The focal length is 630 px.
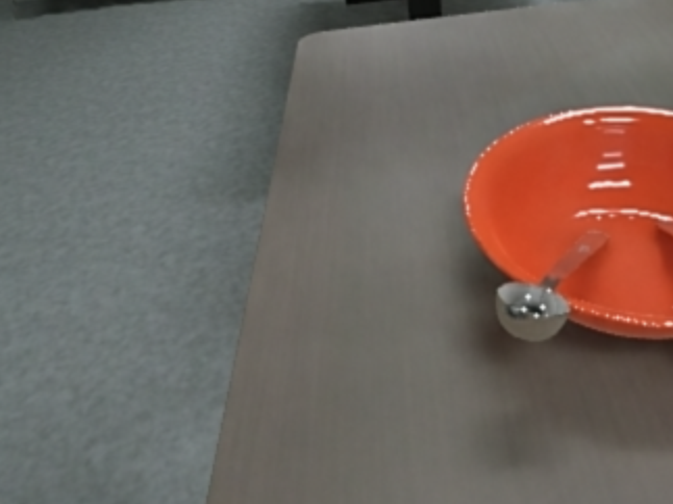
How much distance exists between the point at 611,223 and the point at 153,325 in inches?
48.61

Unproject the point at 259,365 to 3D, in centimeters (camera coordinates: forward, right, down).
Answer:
(33.9, -4.0, 6.1)

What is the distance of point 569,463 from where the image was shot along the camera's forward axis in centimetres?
26.8

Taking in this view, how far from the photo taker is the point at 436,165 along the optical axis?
448mm

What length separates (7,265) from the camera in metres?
1.694

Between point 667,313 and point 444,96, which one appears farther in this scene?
point 444,96

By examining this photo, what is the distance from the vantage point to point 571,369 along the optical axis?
0.992ft

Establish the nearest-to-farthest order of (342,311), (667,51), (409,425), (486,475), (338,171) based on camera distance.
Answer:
(486,475) < (409,425) < (342,311) < (338,171) < (667,51)

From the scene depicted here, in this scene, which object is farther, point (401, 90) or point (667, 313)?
point (401, 90)

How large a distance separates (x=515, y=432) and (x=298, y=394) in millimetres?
108

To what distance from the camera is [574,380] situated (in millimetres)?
298

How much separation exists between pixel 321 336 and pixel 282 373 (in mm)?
30

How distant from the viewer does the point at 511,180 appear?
35.4 cm

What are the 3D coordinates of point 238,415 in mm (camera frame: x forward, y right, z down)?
(317, -48, 81)

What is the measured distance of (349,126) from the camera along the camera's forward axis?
50.8 centimetres

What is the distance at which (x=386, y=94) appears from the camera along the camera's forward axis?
1.764 ft

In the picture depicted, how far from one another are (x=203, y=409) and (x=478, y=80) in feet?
3.036
